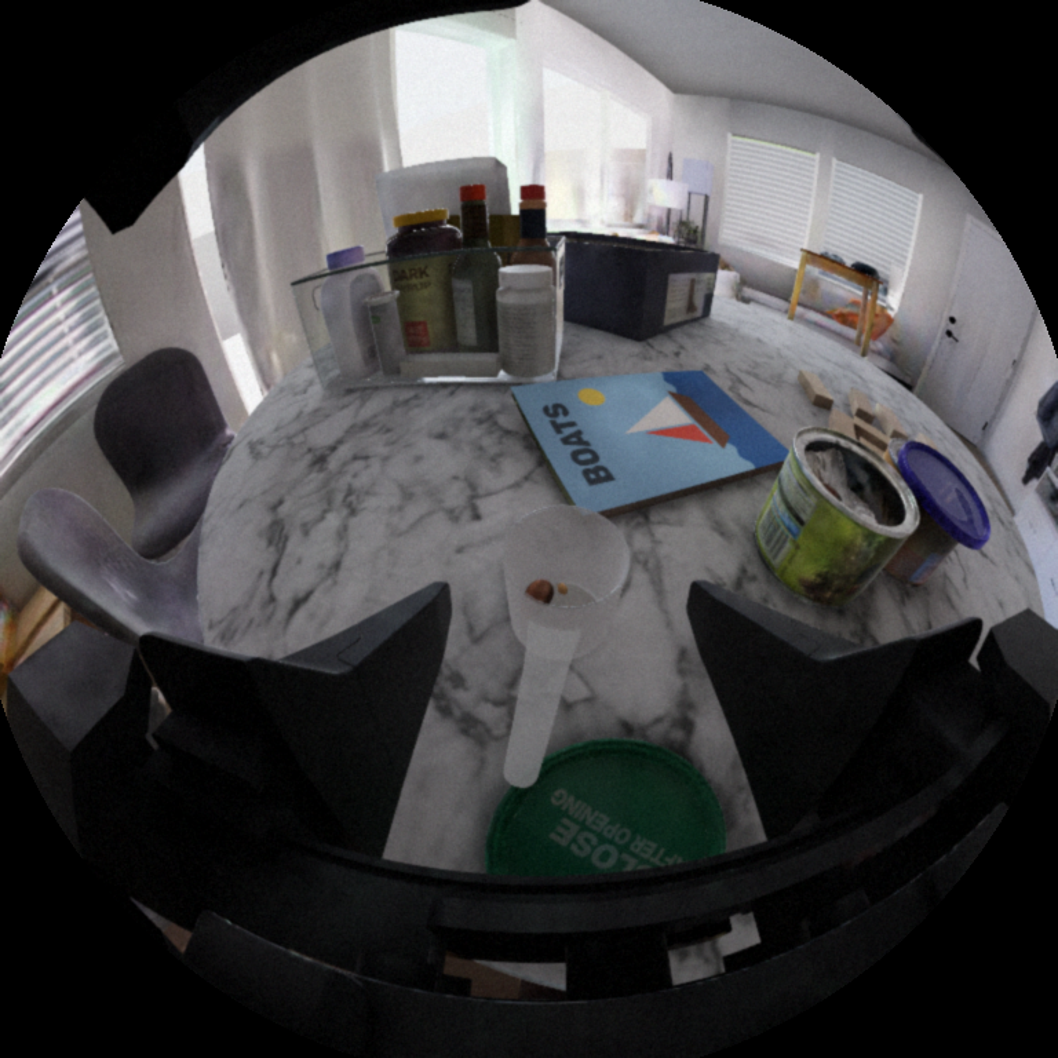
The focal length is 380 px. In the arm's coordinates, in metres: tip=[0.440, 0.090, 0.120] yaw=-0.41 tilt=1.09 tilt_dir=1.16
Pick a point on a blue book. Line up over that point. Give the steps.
Blue book: pixel (610, 449)
Spot straight below the gripper: (566, 642)
Error right in the picture ≈ 0.036 m
Error up in the picture ≈ 0.144 m
Picture right, in the arm's axes = (cos(yaw), sin(yaw)) = (cos(-0.41), sin(-0.41)) = (0.917, -0.399)
Picture up, in the arm's axes = (-sin(yaw), cos(yaw)) = (0.399, 0.917)
Move = error right × picture right + error up × picture up = 0.036 × (0.917, -0.399) + 0.144 × (0.399, 0.917) = (0.090, 0.118) m
New position = tip + move = (0.440, 0.090) + (0.090, 0.118) = (0.530, 0.208) m
Length of the move = √(0.090² + 0.118²) = 0.148 m
Lined up to begin with (within 0.02 m)? 0.148 ≥ 0.02, so no
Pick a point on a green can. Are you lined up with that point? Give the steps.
Green can: pixel (853, 496)
Spot straight below the gripper: (566, 642)
Error right in the picture ≈ 0.181 m
Error up in the picture ≈ 0.076 m
Picture right, in the arm's axes = (cos(yaw), sin(yaw)) = (cos(-0.41), sin(-0.41)) = (0.917, -0.399)
Picture up, in the arm's axes = (-sin(yaw), cos(yaw)) = (0.399, 0.917)
Move = error right × picture right + error up × picture up = 0.181 × (0.917, -0.399) + 0.076 × (0.399, 0.917) = (0.196, -0.003) m
New position = tip + move = (0.440, 0.090) + (0.196, -0.003) = (0.636, 0.087) m
Length of the move = √(0.196² + (-0.003)²) = 0.196 m
Lined up (within 0.02 m)? 0.196 ≥ 0.02, so no
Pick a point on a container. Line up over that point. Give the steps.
Container: pixel (418, 336)
Spot straight below the gripper: (566, 642)
Error right in the picture ≈ -0.116 m
Error up in the picture ≈ 0.267 m
Picture right, in the arm's axes = (cos(yaw), sin(yaw)) = (cos(-0.41), sin(-0.41)) = (0.917, -0.399)
Picture up, in the arm's axes = (-sin(yaw), cos(yaw)) = (0.399, 0.917)
Move = error right × picture right + error up × picture up = -0.116 × (0.917, -0.399) + 0.267 × (0.399, 0.917) = (0.000, 0.291) m
New position = tip + move = (0.440, 0.090) + (0.000, 0.291) = (0.440, 0.381) m
Length of the move = √(0.000² + 0.291²) = 0.291 m
Lined up to begin with (within 0.02 m)? 0.291 ≥ 0.02, so no
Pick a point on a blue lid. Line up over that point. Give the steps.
Blue lid: pixel (955, 491)
Spot straight below the gripper: (566, 642)
Error right in the picture ≈ 0.260 m
Error up in the picture ≈ 0.055 m
Picture right, in the arm's axes = (cos(yaw), sin(yaw)) = (cos(-0.41), sin(-0.41)) = (0.917, -0.399)
Picture up, in the arm's axes = (-sin(yaw), cos(yaw)) = (0.399, 0.917)
Move = error right × picture right + error up × picture up = 0.260 × (0.917, -0.399) + 0.055 × (0.399, 0.917) = (0.260, -0.053) m
New position = tip + move = (0.440, 0.090) + (0.260, -0.053) = (0.700, 0.037) m
Length of the move = √(0.260² + (-0.053)²) = 0.265 m
Lined up to begin with (within 0.02 m)? 0.265 ≥ 0.02, so no
